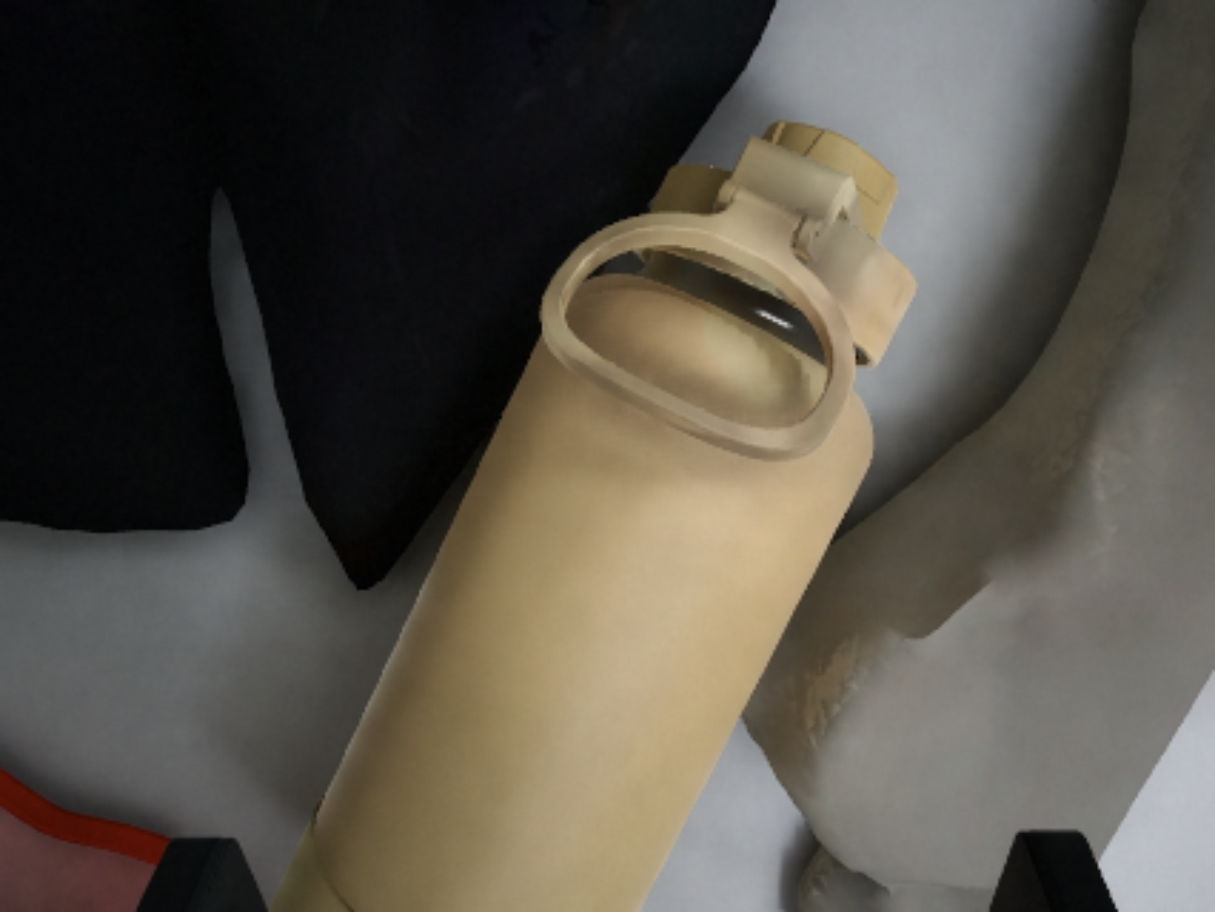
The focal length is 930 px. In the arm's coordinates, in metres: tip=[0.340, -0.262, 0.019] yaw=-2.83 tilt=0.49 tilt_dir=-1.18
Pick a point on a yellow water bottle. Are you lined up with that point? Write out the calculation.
Yellow water bottle: at (591, 597)
Spot straight below the gripper: (651, 604)
Offset right in the image: about -0.013 m
Offset up in the image: about 0.002 m
Image right, in the arm's axes = (cos(yaw), sin(yaw)) = (cos(-2.83), sin(-2.83)) = (-0.952, -0.307)
Image up, in the arm's axes = (-sin(yaw), cos(yaw)) = (0.307, -0.952)
Move = offset right * image right + offset up * image up = -0.013 * (-0.952, -0.307) + 0.002 * (0.307, -0.952) = (0.013, 0.002) m
New position = tip + move = (0.340, -0.262) + (0.013, 0.002) = (0.353, -0.260) m
Distance to move = sqrt(0.013^2 + 0.002^2) = 0.013 m
Lined up (within 0.02 m)? 0.013 < 0.02, so yes
